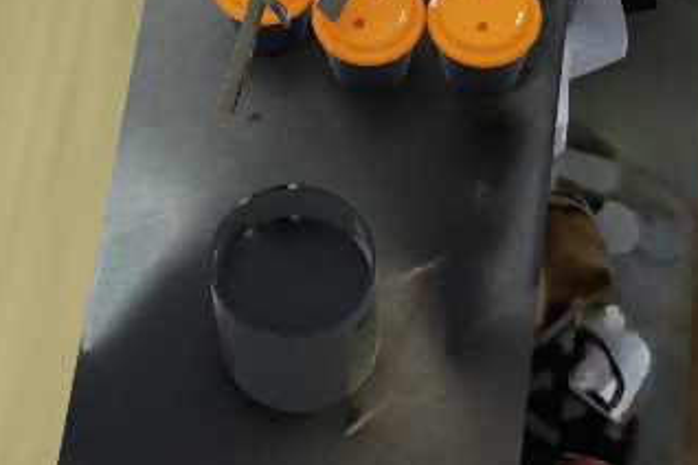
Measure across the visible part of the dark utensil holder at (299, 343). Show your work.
Actual span ≈ 12.1 cm
Edge pixels: (213, 300), (377, 295)
Span in the image = sqrt((377 - 213)^2 + (300 - 295)^2) = 164 px
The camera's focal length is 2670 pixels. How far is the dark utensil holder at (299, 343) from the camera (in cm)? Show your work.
Depth = focal length * actual span / span in the image = 2670 * 12.1 / 164 = 197.0 cm
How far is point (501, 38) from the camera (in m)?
2.093
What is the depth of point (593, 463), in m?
2.345
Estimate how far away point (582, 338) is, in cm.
241.1
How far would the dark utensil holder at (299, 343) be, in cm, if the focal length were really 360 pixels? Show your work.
Depth = focal length * actual span / span in the image = 360 * 12.1 / 164 = 26.6 cm
